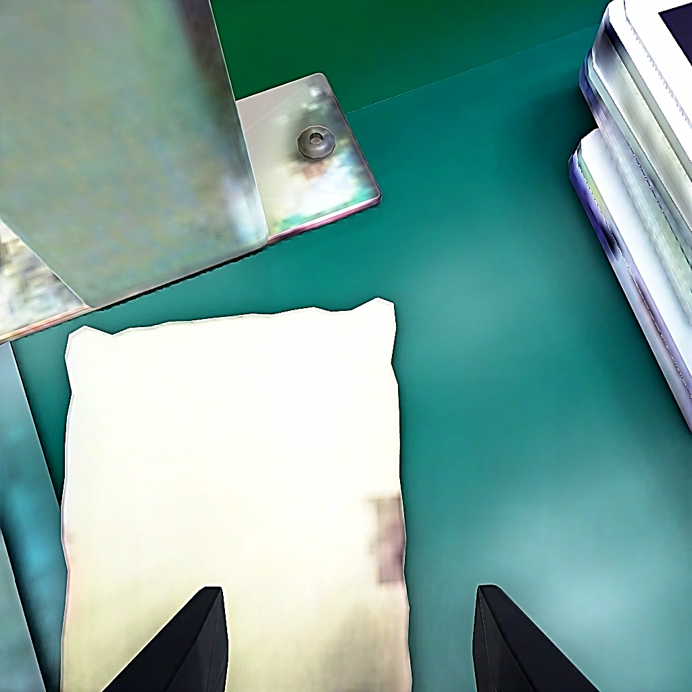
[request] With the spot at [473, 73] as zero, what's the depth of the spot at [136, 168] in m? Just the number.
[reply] -0.064
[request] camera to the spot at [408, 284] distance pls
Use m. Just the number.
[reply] 0.170
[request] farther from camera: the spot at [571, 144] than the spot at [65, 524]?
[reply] yes
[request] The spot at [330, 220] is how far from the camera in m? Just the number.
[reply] 0.174
